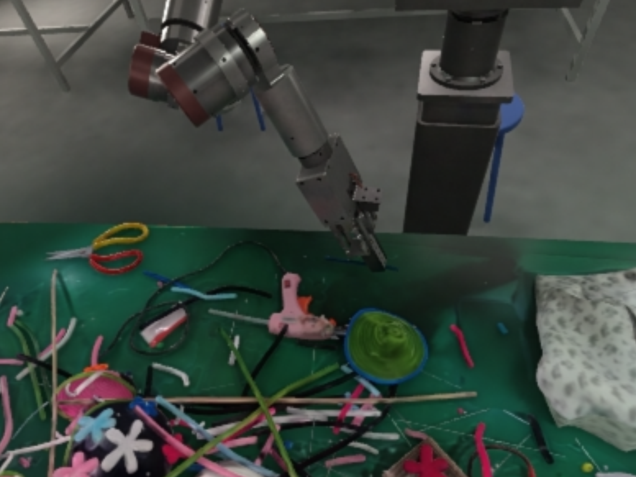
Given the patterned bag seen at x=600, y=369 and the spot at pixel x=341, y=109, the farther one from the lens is the spot at pixel x=341, y=109.
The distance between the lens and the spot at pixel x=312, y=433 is 534 mm.
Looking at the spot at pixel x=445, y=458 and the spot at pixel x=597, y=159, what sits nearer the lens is the spot at pixel x=445, y=458.
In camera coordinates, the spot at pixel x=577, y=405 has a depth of 514 mm.
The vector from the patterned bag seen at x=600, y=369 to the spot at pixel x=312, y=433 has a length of 358 mm.
